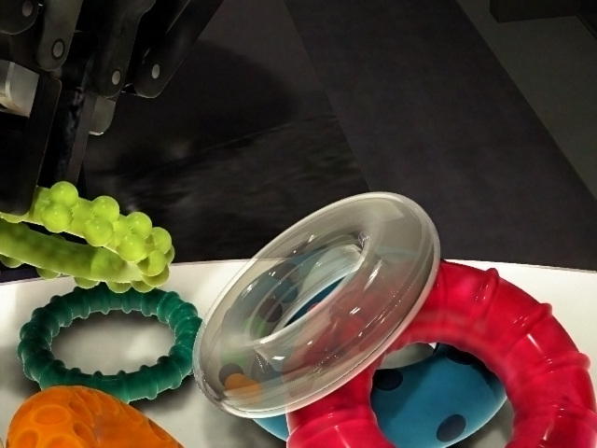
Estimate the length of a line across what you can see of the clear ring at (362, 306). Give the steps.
Real size ≈ 8.2 cm
Edge pixels: (205, 395), (429, 216)
Size in the image = √((429 − 205)² + (395 − 216)²) = 287 px
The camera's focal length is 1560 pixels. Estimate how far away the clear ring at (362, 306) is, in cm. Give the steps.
Depth = focal length × real size ÷ size in the image = 1560 × 8.2 ÷ 287 = 44.6 cm
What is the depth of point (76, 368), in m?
0.51
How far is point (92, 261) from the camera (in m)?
0.46
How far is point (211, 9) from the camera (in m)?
0.47
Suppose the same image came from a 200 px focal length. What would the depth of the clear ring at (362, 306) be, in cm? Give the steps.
Depth = focal length × real size ÷ size in the image = 200 × 8.2 ÷ 287 = 5.7 cm
